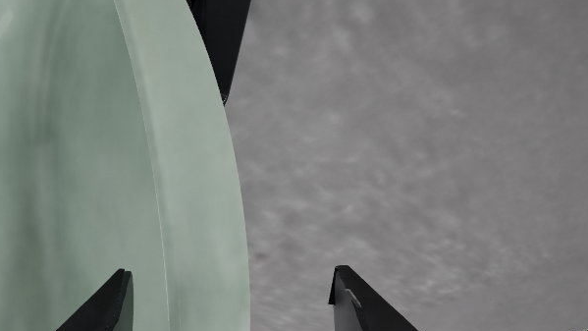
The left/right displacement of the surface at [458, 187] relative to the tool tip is 9.4 cm right.
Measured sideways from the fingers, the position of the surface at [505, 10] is 8.9 cm right.
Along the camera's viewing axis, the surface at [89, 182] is 22.4 cm out.
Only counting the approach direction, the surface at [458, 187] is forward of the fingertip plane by 13.0 cm.
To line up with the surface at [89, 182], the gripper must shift left.
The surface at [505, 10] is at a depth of 22.2 cm.
